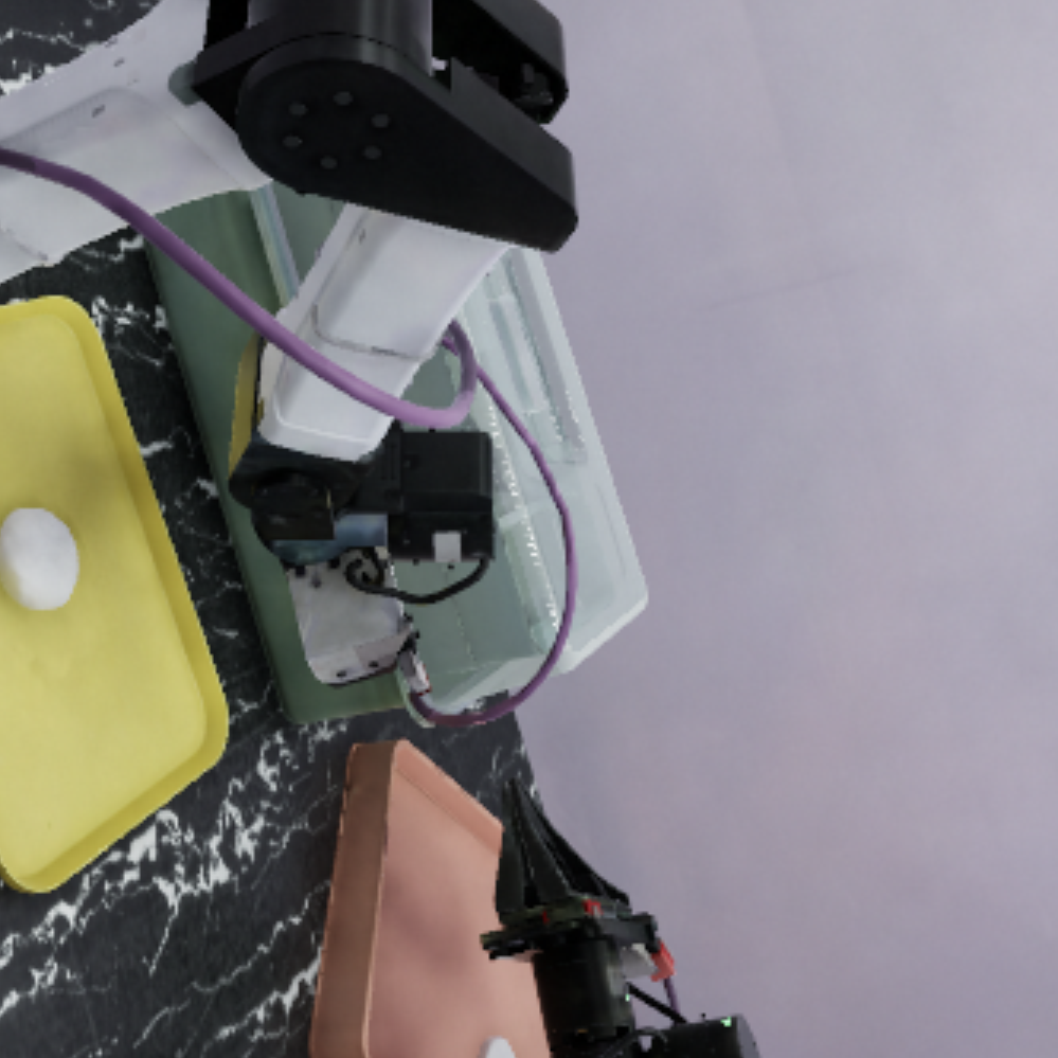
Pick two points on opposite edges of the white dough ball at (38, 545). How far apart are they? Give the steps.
Actual size: about 5.8 cm
Opposite edges: (38, 509), (38, 610)
Size in pixels = 610 - 509 = 101 px
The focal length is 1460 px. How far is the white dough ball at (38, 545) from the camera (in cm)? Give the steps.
Depth = focal length * actual size / size in pixels = 1460 * 5.8 / 101 = 83.8 cm
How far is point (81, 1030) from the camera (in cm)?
76.9
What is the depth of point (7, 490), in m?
0.840
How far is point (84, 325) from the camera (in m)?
0.932
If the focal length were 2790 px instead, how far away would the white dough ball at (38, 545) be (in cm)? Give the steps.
Depth = focal length * actual size / size in pixels = 2790 * 5.8 / 101 = 160.2 cm
